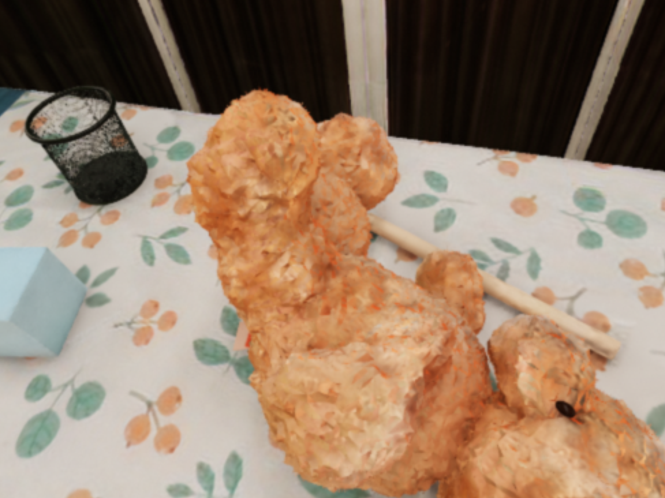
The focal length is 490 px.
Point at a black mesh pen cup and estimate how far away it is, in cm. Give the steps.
Pixel: (100, 183)
Edge pixels: (59, 170), (120, 120)
Apparent size = √((120 - 59)² + (170 - 120)²) = 79 px
Physical size ≈ 8.2 cm
Distance from the camera = focal length · physical size / apparent size = 490 · 8.2 / 79 = 50.9 cm
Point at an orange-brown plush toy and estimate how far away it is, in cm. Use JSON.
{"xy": [325, 360], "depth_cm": 24.7}
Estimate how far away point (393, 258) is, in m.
0.457
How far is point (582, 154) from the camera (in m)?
1.178
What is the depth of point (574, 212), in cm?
47.0
